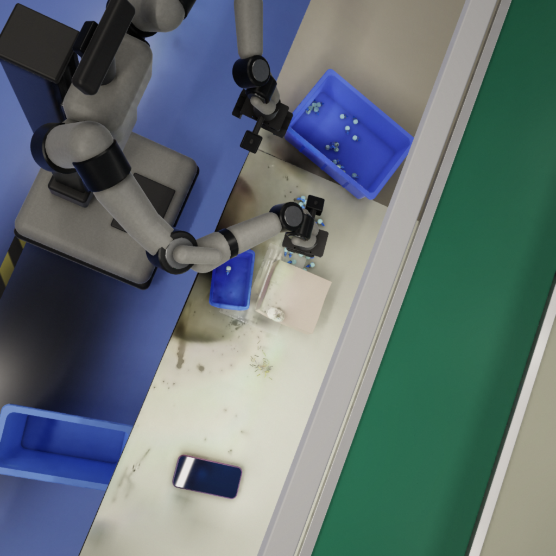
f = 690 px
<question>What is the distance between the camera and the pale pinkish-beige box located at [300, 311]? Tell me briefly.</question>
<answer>1.7 metres, roughly.</answer>
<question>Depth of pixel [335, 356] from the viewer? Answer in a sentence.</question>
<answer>Its depth is about 1.0 metres.</answer>
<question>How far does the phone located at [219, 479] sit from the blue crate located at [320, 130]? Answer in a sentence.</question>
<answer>It comes to 0.9 metres.</answer>
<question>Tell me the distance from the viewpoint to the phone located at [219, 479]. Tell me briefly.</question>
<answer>Around 1.7 metres.</answer>
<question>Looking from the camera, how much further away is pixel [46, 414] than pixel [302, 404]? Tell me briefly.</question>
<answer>About 0.3 metres further away.</answer>
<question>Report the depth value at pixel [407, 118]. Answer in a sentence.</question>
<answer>Pixel [407, 118] sits about 1.9 metres away.</answer>
